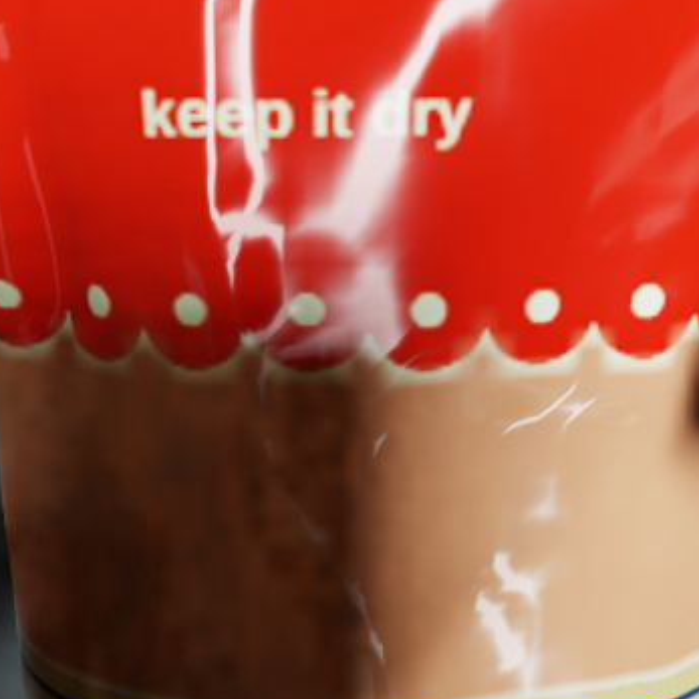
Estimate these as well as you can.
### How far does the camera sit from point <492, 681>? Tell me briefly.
Along the camera's viewing axis, point <492, 681> is 0.089 meters out.

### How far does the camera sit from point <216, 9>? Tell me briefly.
Along the camera's viewing axis, point <216, 9> is 0.069 meters out.

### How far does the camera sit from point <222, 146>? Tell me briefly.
Along the camera's viewing axis, point <222, 146> is 0.072 meters out.

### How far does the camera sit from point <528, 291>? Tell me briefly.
Along the camera's viewing axis, point <528, 291> is 0.077 meters out.

